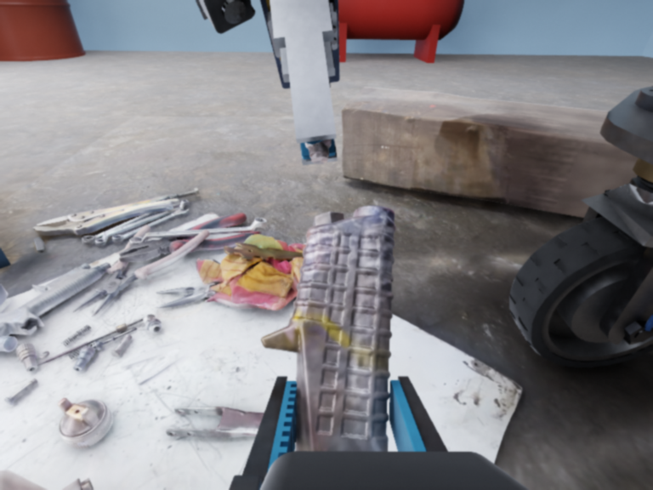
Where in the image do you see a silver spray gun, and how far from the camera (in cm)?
[62,291], 42.1 cm

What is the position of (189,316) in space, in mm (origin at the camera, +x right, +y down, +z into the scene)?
(-163, 84, 416)

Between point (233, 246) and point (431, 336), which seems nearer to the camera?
point (431, 336)

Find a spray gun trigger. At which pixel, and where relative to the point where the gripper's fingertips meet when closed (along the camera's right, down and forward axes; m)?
(241, 426), offset (-0.078, 0.099, 0.172)

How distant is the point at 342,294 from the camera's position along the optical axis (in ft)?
0.411

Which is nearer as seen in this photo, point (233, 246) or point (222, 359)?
point (222, 359)

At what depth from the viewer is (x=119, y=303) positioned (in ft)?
1.417

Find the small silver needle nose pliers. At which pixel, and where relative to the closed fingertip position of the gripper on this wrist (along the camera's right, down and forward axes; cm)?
[199,293], offset (-16.3, 0.5, 30.7)

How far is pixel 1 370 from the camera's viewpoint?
0.351m

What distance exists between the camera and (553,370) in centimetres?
36.4

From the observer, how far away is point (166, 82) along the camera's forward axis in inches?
66.22

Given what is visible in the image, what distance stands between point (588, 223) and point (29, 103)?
5.670ft

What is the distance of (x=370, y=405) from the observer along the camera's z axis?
113mm

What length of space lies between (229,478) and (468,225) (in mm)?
513

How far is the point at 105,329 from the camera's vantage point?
39.7cm

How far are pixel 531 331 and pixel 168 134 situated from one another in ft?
3.330

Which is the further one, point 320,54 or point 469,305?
point 469,305

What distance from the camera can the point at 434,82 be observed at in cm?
178.4

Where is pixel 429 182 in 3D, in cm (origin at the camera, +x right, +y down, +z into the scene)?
(19.1, -11.6, 64.8)

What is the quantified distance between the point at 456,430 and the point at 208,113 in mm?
1207
